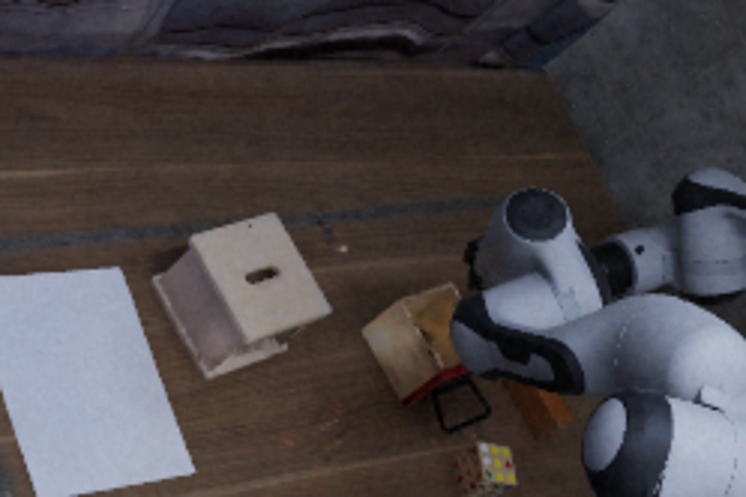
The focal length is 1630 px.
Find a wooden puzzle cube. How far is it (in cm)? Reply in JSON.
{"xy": [480, 471], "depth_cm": 212.4}
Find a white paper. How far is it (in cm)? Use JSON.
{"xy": [91, 369], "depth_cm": 192.8}
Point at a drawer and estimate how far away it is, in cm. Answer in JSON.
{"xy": [423, 357], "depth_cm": 214.4}
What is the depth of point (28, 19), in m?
2.07
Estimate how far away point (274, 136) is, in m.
2.33
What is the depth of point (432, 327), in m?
2.27
